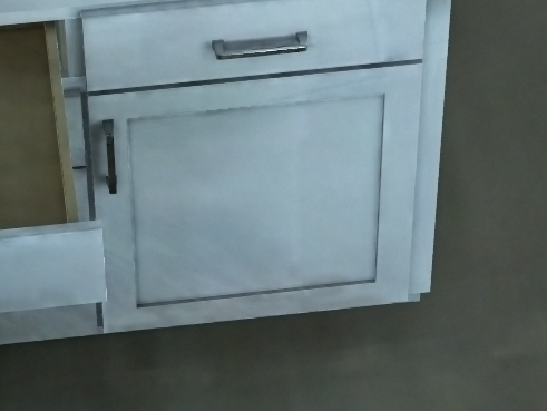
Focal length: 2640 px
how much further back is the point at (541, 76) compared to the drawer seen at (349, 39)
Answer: About 1.03 meters
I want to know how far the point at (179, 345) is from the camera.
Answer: About 4.66 meters
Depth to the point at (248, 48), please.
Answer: About 4.07 meters
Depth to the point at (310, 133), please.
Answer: About 4.24 meters
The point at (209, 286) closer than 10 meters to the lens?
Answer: Yes
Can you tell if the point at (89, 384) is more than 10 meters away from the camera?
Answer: No
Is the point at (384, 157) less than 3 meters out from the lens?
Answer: No
